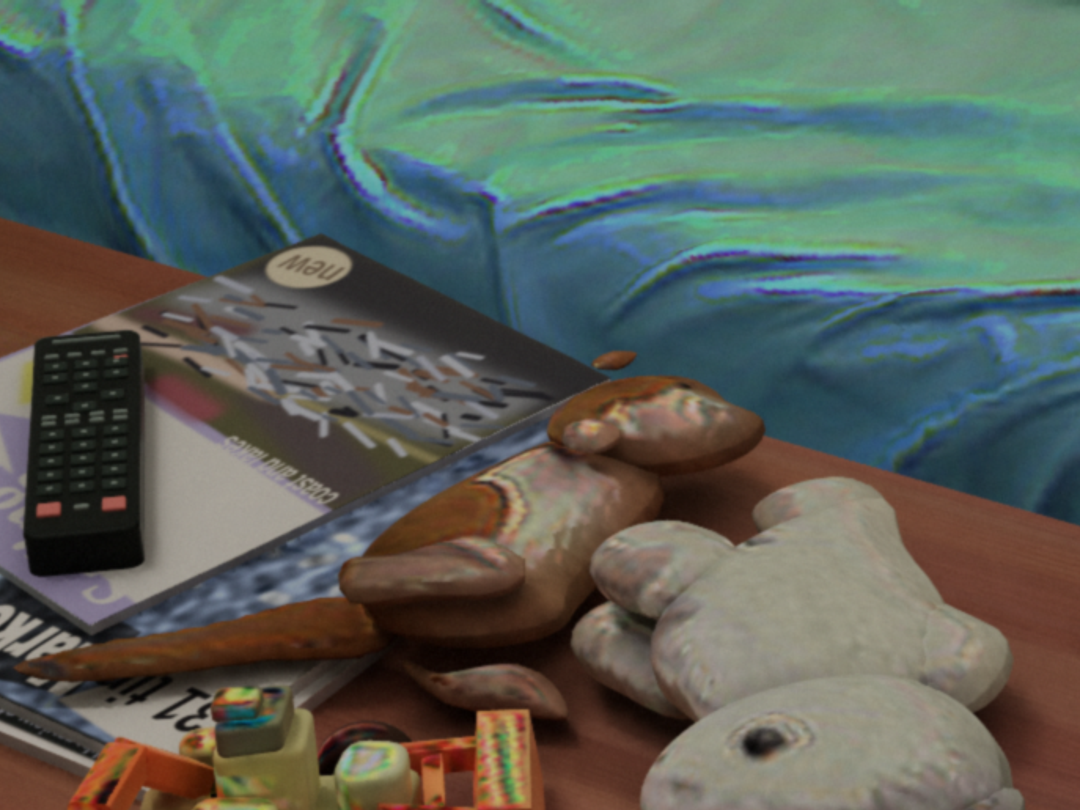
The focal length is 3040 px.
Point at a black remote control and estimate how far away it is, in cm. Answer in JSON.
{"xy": [74, 382], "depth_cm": 121.5}
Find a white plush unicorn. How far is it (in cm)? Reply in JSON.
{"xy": [824, 721], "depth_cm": 94.4}
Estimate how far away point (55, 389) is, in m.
1.211
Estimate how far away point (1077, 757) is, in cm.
105.2
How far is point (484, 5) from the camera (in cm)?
171.8
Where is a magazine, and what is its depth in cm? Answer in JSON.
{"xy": [407, 368], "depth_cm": 125.9}
